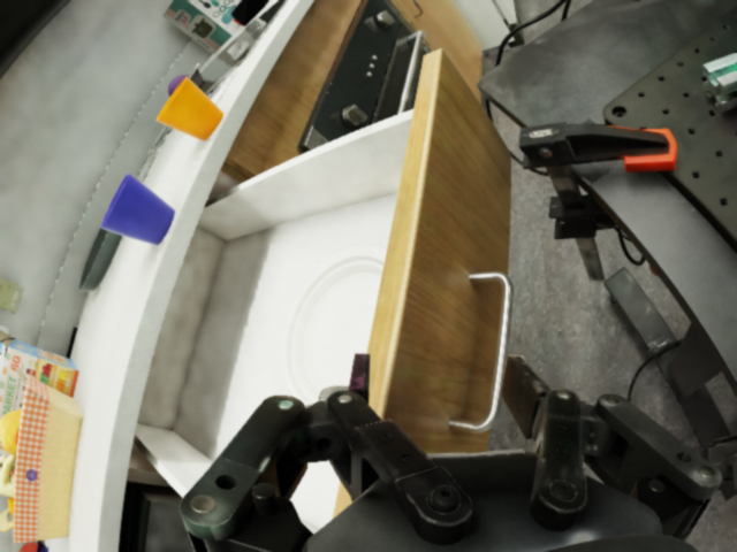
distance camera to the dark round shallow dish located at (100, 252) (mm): 623
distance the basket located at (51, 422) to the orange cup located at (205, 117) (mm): 504
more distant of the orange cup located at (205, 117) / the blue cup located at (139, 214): orange cup
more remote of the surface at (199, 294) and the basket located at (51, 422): surface at (199, 294)
